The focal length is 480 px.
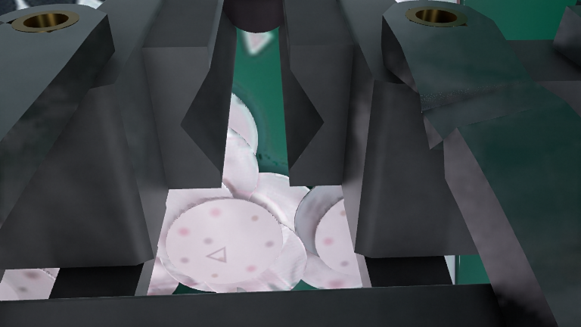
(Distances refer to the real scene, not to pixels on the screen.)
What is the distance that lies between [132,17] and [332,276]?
0.191 m

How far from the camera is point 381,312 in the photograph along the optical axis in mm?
25

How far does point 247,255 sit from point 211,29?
16.2 centimetres

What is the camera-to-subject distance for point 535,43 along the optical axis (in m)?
0.054

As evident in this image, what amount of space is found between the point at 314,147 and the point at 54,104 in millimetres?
36

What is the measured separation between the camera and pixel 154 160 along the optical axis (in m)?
0.061

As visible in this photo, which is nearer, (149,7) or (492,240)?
(492,240)

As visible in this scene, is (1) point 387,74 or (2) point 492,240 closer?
(2) point 492,240

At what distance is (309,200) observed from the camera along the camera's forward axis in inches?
8.08

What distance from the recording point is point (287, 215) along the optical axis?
8.27 inches

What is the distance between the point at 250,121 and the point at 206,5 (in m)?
0.114

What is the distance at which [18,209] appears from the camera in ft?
0.171

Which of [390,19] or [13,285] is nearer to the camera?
[390,19]

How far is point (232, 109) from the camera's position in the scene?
0.179 metres

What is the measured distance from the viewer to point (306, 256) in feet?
0.717

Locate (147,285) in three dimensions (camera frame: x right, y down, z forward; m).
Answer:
(-0.018, 0.015, 0.061)

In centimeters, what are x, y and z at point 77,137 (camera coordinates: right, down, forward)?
(-2.1, -0.3, 4.7)

